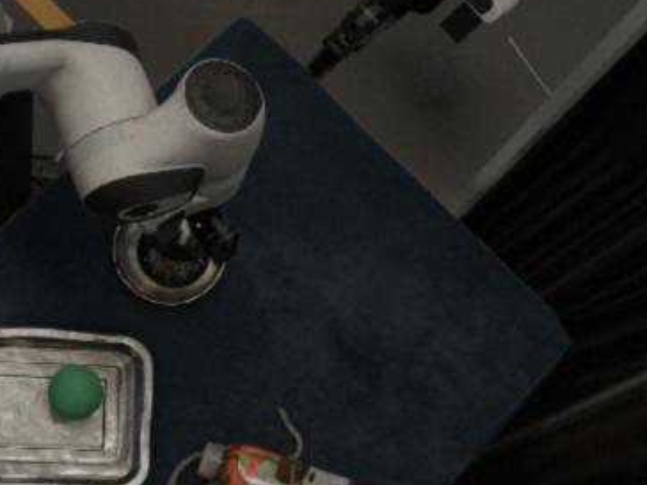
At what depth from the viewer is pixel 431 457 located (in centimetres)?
155.0

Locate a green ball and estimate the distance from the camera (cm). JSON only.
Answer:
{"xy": [70, 388], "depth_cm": 141.4}

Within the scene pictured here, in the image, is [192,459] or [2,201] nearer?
[192,459]

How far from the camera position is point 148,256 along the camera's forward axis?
1548mm

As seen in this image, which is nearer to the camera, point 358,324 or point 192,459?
point 192,459

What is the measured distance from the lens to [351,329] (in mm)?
1578

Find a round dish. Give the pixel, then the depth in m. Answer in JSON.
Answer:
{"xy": [153, 292], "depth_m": 1.534}

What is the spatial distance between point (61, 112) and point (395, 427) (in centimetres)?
63.2

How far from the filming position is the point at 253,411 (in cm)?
151.8

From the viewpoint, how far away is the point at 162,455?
147.7 cm

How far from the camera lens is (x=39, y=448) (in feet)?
4.742

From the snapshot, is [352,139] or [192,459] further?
[352,139]

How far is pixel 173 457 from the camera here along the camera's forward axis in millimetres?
1479

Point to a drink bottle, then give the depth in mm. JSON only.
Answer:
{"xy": [294, 478], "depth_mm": 1444}

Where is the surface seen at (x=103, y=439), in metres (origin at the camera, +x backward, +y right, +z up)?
(-1.465, -0.254, -0.228)

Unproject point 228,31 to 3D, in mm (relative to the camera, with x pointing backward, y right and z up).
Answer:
(-1669, -123, 272)

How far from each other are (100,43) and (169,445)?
0.546m

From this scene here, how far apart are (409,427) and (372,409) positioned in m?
0.050

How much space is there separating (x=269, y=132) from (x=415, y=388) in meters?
0.371

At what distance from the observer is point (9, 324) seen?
1.485m
